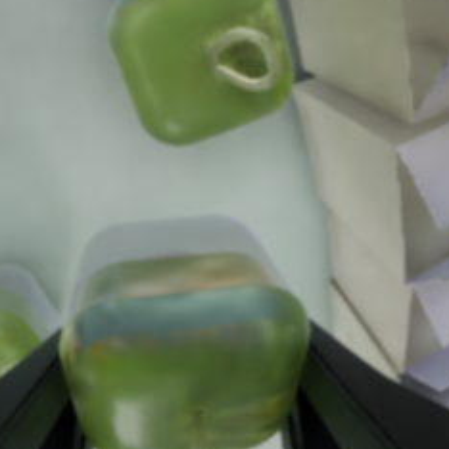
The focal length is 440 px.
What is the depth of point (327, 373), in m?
0.063
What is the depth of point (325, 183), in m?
0.163
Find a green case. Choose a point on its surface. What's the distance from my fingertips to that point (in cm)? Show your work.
Where the fingertips would meet: pixel (184, 342), depth ~ 9.4 cm
Green case: pixel (185, 35), depth ~ 10.2 cm
Ahead = object depth - fingertip depth = 10.2 - 9.4 = 0.8 cm
Right of the fingertips ~ 0.0 cm
Down from the fingertips ~ -7.1 cm
Distance = sqrt(ahead**2 + right**2 + down**2) = sqrt(0.8**2 + 0.0**2 + (-7.1)**2) = 7.1 cm
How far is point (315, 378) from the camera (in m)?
0.067
